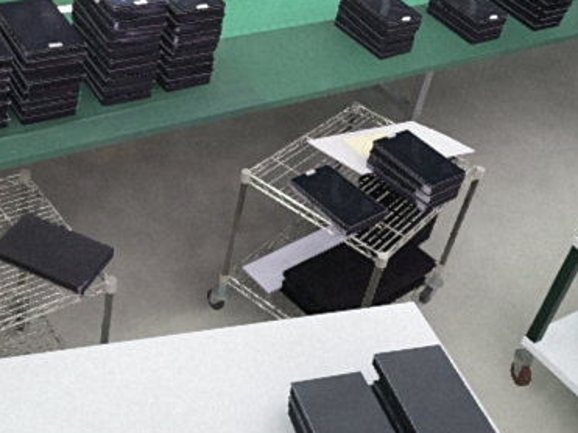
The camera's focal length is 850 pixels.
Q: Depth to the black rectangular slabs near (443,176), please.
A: 2.45 meters
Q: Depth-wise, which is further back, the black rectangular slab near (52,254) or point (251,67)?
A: point (251,67)
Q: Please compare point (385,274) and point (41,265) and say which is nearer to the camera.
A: point (41,265)
